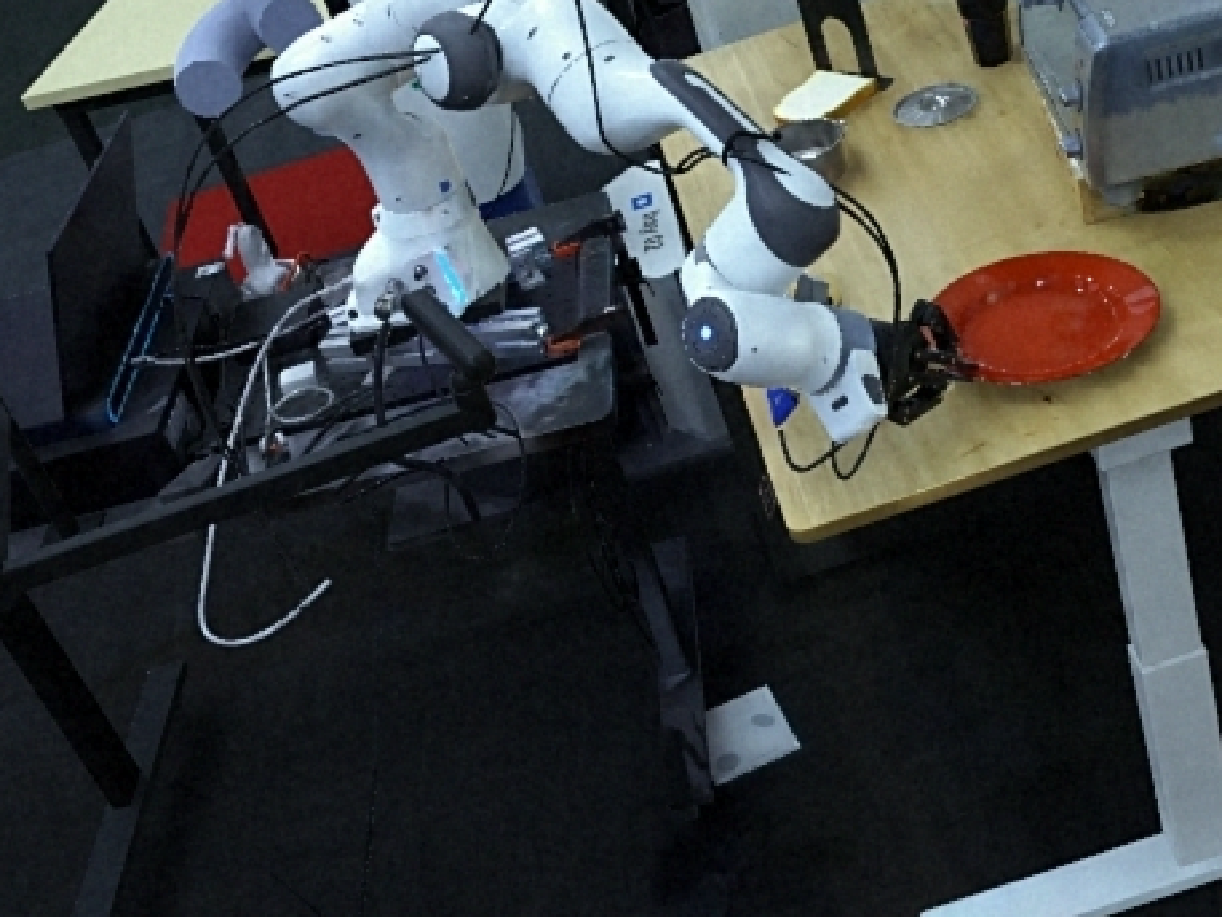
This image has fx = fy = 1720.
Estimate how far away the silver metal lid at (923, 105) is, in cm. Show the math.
True size ≈ 11.5 cm
Edges: (893, 105), (973, 105)
Apparent size = 973 - 893 = 80 px
Depth = focal length × true size / apparent size = 1720 × 11.5 / 80 = 247.2 cm
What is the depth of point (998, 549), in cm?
283.1
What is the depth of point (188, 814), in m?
2.792
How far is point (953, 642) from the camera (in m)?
2.672
